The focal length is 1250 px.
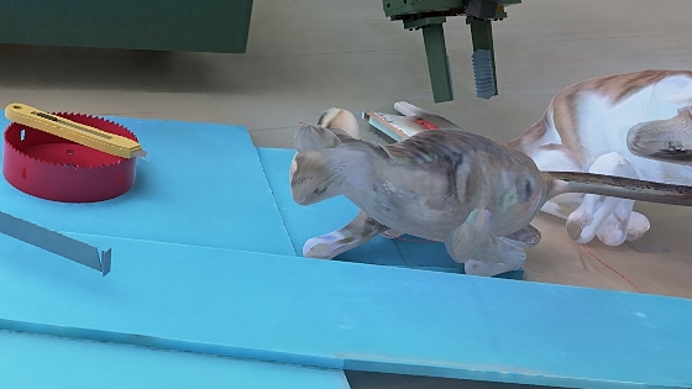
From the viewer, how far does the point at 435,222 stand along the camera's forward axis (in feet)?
3.35

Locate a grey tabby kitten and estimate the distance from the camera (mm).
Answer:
(409,177), 1008 mm

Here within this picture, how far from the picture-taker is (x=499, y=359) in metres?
0.91

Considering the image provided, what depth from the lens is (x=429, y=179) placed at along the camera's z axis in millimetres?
1012

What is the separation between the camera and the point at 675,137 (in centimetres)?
104.2

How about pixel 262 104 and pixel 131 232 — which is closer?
pixel 131 232

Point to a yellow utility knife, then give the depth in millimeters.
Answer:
[22,116], 1074 millimeters

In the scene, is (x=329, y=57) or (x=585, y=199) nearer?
(x=585, y=199)

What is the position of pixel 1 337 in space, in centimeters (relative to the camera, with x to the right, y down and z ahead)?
(-23.4, 9.8, 84.1)

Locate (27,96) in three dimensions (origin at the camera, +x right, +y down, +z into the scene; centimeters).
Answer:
(-33.0, -10.1, 128.2)

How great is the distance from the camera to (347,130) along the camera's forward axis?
99.5 centimetres

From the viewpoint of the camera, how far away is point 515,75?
160.5 cm

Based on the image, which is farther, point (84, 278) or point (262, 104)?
point (262, 104)

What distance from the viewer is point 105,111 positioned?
4.201ft

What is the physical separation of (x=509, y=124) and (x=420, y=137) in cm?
41.7

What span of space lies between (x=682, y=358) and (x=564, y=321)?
0.296 ft

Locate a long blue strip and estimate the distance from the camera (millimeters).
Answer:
(174, 280), 932 millimeters

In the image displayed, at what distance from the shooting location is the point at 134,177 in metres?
1.08

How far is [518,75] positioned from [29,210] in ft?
2.56

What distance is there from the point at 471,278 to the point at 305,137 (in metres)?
0.18
